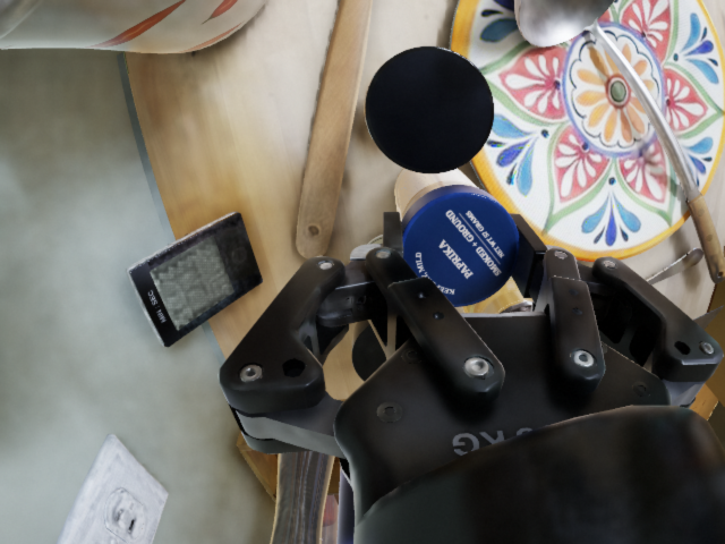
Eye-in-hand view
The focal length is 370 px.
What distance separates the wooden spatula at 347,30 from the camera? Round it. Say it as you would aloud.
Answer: Nineteen centimetres.
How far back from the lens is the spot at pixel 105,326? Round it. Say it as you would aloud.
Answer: Eighteen centimetres.
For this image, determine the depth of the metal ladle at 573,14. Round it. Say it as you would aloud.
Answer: Eighteen centimetres.
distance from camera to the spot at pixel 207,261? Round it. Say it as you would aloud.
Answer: Twenty-three centimetres.
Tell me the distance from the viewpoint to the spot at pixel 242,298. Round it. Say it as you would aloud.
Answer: Twenty-nine centimetres.
